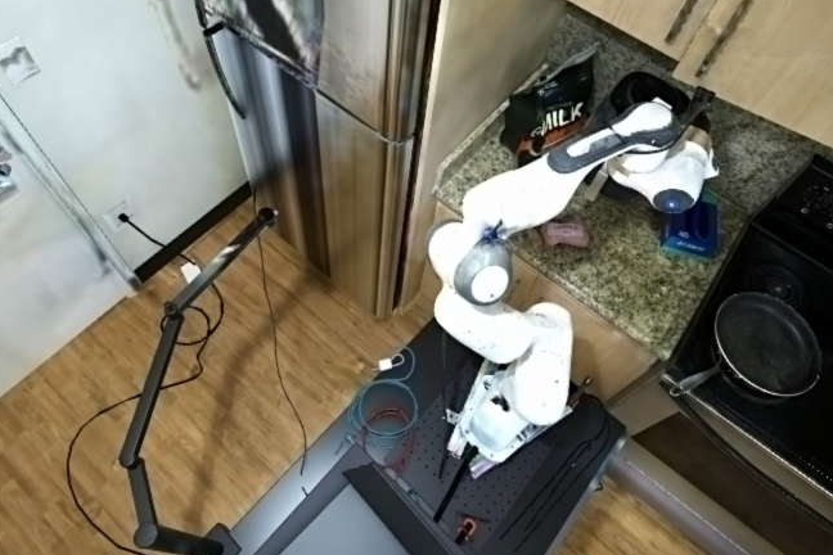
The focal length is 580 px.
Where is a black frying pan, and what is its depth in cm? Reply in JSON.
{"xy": [793, 364], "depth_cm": 151.5}
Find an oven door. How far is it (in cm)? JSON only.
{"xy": [685, 449], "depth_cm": 169.9}
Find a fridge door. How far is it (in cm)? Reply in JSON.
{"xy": [349, 224], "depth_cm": 196.5}
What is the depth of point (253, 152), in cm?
211.3
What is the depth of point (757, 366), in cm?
150.2
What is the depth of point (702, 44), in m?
1.22
